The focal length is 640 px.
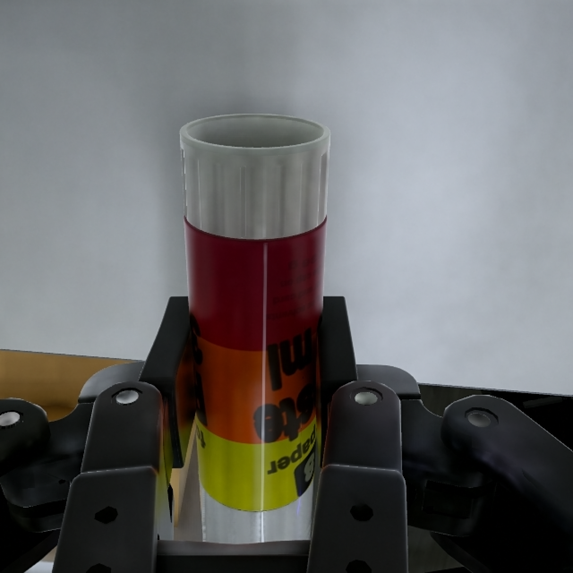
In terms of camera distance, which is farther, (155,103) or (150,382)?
(155,103)

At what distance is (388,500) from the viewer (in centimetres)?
8.5

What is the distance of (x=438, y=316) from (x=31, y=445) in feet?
0.48

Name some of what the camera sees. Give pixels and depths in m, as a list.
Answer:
- glue stick [240, 320]: 0.126 m

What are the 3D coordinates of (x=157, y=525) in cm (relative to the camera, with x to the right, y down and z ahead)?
(-1.8, 3.2, 8.8)

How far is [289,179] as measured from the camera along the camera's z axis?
11.5cm

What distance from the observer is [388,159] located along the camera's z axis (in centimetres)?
19.2

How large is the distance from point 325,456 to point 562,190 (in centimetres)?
13.6

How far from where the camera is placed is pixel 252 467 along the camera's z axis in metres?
0.14

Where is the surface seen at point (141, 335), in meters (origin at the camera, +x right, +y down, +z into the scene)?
(-0.049, 0.017, 0.218)

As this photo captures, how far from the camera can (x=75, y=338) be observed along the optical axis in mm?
219

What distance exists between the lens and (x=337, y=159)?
0.19m

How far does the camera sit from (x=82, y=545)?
79mm

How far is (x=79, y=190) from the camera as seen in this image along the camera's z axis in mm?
195

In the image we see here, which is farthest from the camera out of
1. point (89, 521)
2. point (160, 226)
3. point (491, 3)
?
point (160, 226)

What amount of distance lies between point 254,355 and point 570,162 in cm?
12.2

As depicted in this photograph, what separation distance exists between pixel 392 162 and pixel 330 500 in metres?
0.13

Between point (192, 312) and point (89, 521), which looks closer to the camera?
point (89, 521)
